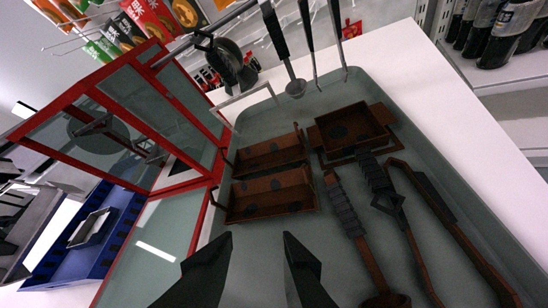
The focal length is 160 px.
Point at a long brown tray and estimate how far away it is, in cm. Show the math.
Location: (273, 193)
Edges: (221, 210), (317, 186)
Size in pixels = √((317 − 221)² + (210 − 186)²) = 99 px
Physical size ≈ 11.6 cm
Distance from the camera = focal length × physical size / size in pixels = 160 × 11.6 / 99 = 18.7 cm
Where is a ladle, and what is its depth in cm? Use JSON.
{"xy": [341, 204], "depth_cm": 15.2}
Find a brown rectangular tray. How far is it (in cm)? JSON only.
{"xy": [354, 134], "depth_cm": 21.4}
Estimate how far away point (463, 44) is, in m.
0.594
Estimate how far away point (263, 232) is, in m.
0.190
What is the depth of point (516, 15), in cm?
41.6
